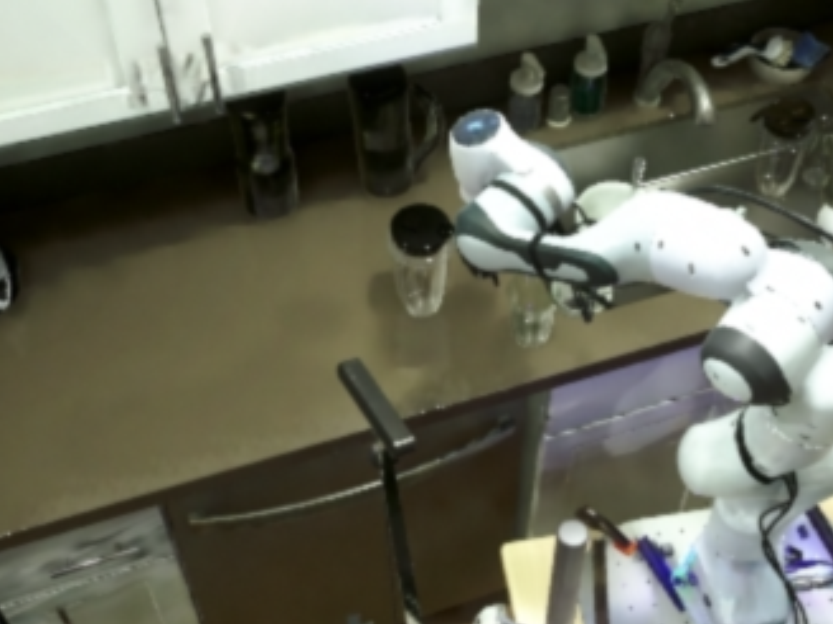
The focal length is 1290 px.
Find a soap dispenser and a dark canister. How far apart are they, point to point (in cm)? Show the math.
Soap dispenser: at (590, 90), depth: about 240.5 cm
Dark canister: at (252, 140), depth: about 212.2 cm
Difference across the image: about 59.0 cm
Depth difference = 240.5 - 212.2 = 28.3 cm
Total distance = sqrt(difference across the image^2 + depth difference^2) = sqrt(59.0^2 + 28.3^2) = 65.4 cm
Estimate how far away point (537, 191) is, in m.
1.671
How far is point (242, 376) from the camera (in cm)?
207.0
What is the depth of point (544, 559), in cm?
209.6
